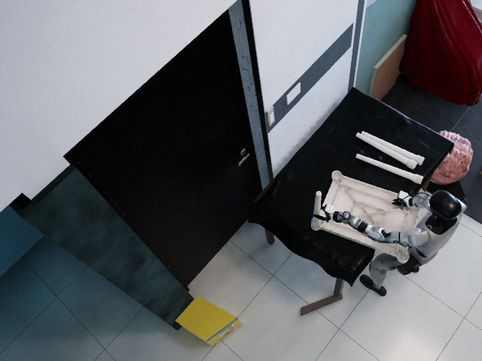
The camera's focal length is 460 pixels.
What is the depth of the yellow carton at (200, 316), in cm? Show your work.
Real size: about 34.9 cm
Edge pixels: (186, 307), (228, 334)
Apparent size = sqrt((228 - 186)^2 + (334 - 307)^2) = 50 px
Depth = focal length * real size / apparent size = 460 * 34.9 / 50 = 321.1 cm
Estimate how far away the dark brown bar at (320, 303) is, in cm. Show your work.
Real size: about 31.3 cm
Edge pixels: (300, 312), (341, 295)
Apparent size = sqrt((341 - 300)^2 + (312 - 295)^2) = 44 px
Depth = focal length * real size / apparent size = 460 * 31.3 / 44 = 327.2 cm
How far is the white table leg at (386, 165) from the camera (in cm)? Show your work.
Real size: about 41.3 cm
Edge pixels: (357, 154), (421, 180)
Apparent size = sqrt((421 - 357)^2 + (180 - 154)^2) = 69 px
Depth = focal length * real size / apparent size = 460 * 41.3 / 69 = 275.3 cm
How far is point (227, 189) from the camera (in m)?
3.001
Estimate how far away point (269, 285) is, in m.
3.341
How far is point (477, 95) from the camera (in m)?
3.501
